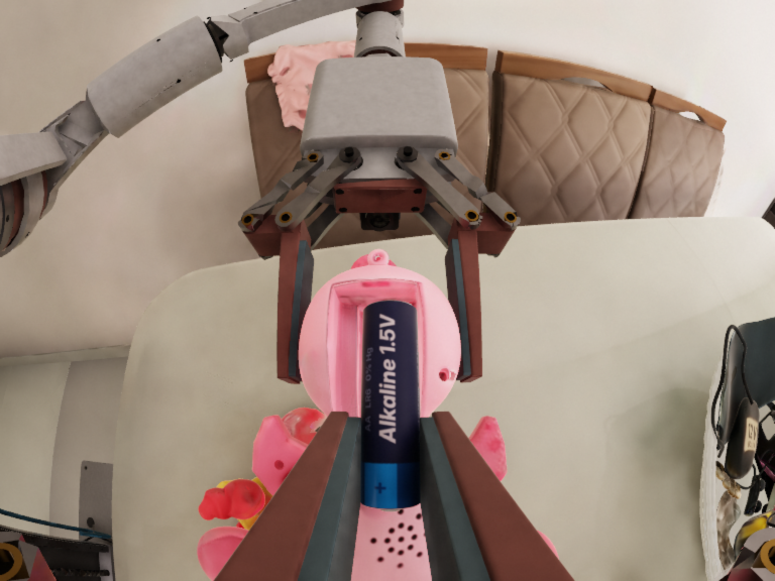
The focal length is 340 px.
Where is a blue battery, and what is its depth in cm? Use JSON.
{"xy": [393, 444], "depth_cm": 6.7}
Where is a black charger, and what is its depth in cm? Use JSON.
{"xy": [745, 421], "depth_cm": 17.6}
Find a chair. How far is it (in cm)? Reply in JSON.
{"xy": [695, 158], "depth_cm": 62.5}
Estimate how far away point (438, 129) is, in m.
0.156
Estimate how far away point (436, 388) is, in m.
0.111
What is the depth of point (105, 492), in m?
0.508
